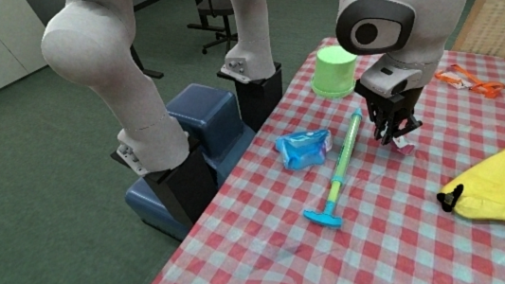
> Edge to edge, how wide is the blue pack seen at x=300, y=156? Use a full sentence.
The real-world width of the blue pack seen at x=300, y=156 is close to 13.3 cm.
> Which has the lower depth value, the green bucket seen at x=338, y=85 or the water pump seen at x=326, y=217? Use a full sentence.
In this photo, of the green bucket seen at x=338, y=85 and the water pump seen at x=326, y=217, the one closer to the camera is the water pump.
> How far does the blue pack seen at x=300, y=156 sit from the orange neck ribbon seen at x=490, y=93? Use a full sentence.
The blue pack seen at x=300, y=156 lies at a distance from the orange neck ribbon seen at x=490, y=93 of about 66.8 cm.
